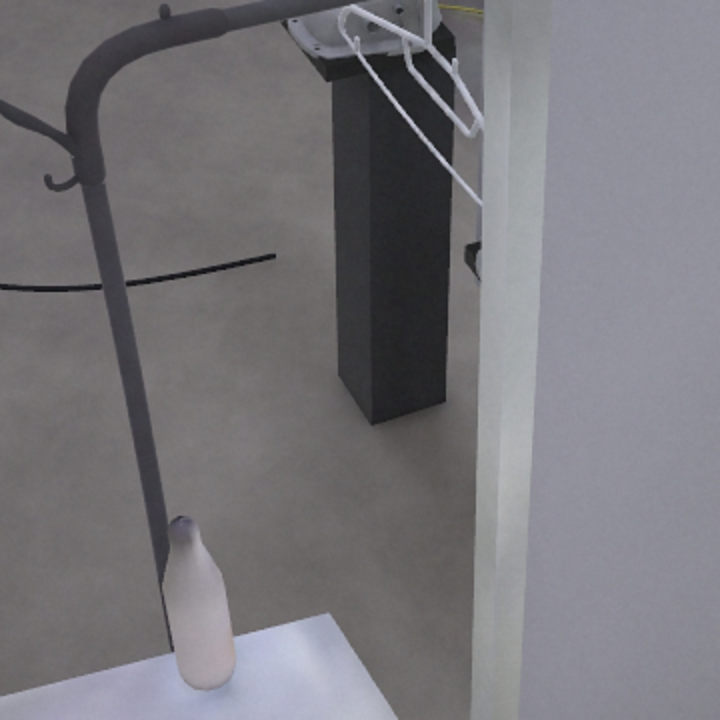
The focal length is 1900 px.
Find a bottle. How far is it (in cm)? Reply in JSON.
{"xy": [191, 629], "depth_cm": 173.1}
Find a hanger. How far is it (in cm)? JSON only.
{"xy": [397, 31], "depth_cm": 167.6}
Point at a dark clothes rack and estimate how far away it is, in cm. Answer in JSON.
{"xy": [81, 139], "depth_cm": 147.2}
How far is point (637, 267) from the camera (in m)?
1.359
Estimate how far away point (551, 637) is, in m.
1.573
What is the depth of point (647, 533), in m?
1.562
